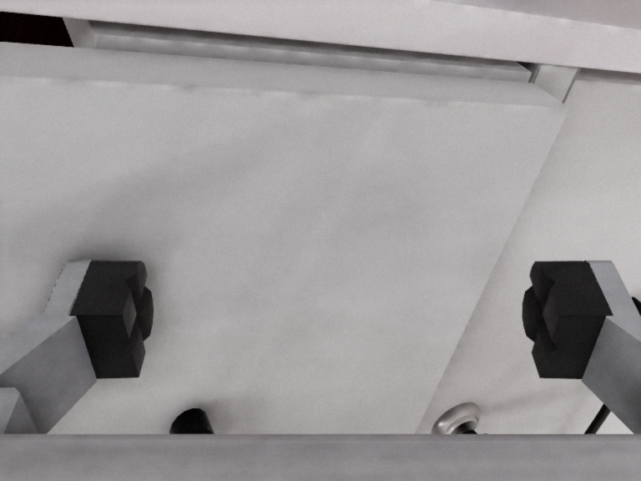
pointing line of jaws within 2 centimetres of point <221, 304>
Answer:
no
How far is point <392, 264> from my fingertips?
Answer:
~4.0 centimetres
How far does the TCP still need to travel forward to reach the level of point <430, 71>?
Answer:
~5.0 centimetres
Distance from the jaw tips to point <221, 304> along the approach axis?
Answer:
~1.1 centimetres
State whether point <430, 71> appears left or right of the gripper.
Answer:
right
